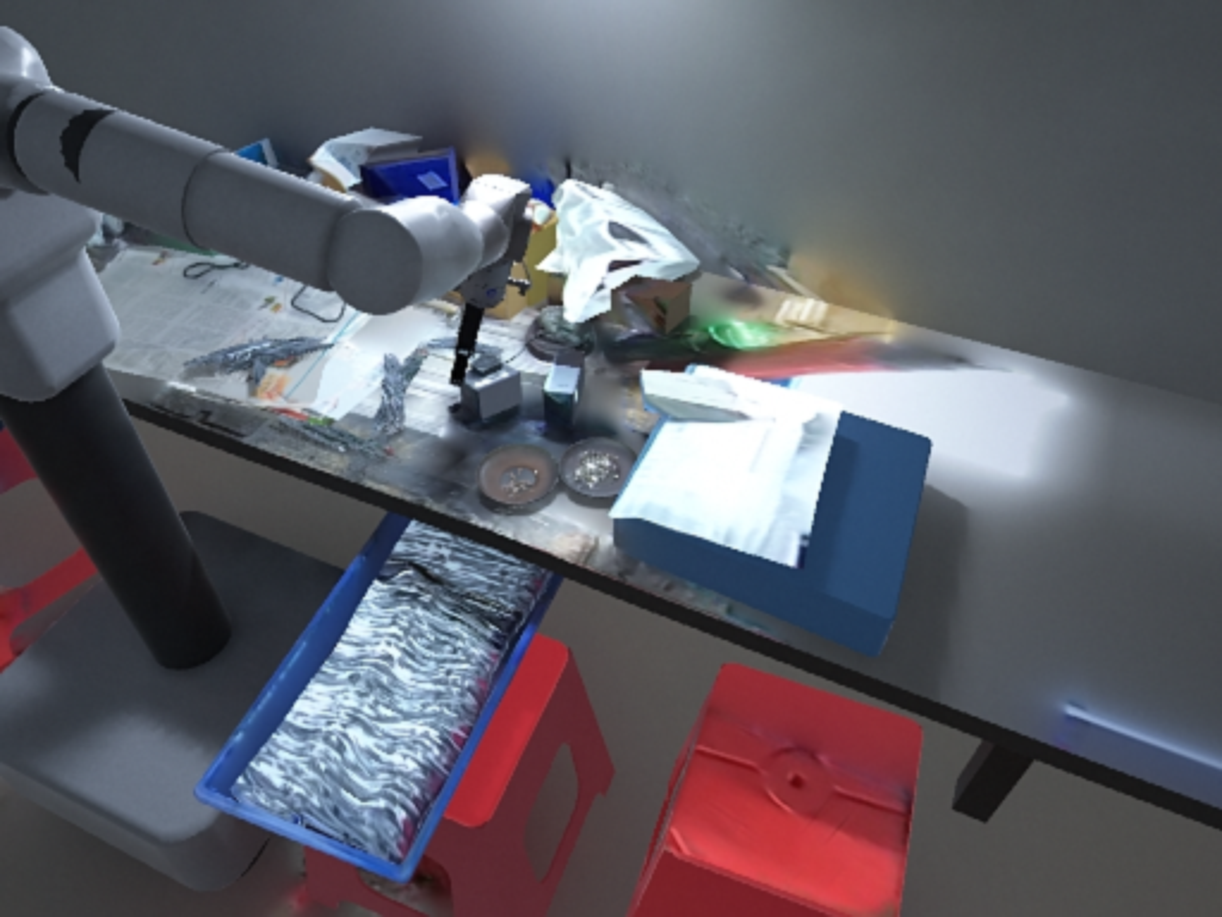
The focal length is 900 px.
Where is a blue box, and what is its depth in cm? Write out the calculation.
Pixel: (795, 540)
Endpoints: (644, 448), (908, 551)
Size in the image = sqrt((908 - 644)^2 + (551 - 448)^2) = 283 px
Physical size ≈ 35.8 cm
Distance from the camera = focal length * physical size / size in the image = 900 * 35.8 / 283 = 113.9 cm
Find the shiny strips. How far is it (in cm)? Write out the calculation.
Pixel: (383, 622)
Endpoints: (355, 609), (460, 654)
Size in the image = sqrt((460 - 355)^2 + (654 - 609)^2) = 114 px
Physical size ≈ 16.6 cm
Distance from the camera = focal length * physical size / size in the image = 900 * 16.6 / 114 = 131.1 cm
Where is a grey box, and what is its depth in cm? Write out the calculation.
Pixel: (488, 383)
Endpoints: (461, 397), (520, 371)
Size in the image = sqrt((520 - 461)^2 + (397 - 371)^2) = 64 px
Physical size ≈ 10.2 cm
Distance from the camera = focal length * physical size / size in the image = 900 * 10.2 / 64 = 143.4 cm
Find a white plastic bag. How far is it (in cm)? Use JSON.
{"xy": [583, 251], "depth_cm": 148.2}
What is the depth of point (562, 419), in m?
1.350
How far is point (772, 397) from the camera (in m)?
1.246
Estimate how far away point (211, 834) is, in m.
1.319
